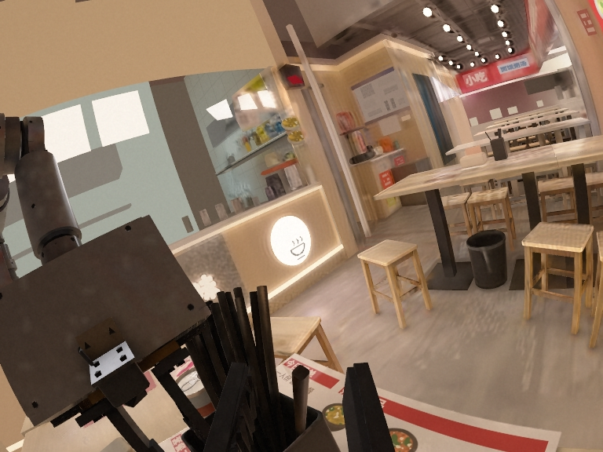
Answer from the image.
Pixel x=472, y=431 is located twenty-three centimetres from the end effector's fingertips.
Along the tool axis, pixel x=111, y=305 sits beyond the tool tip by three centimetres.
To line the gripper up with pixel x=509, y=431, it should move twenty centimetres to the right and fourteen centimetres down.
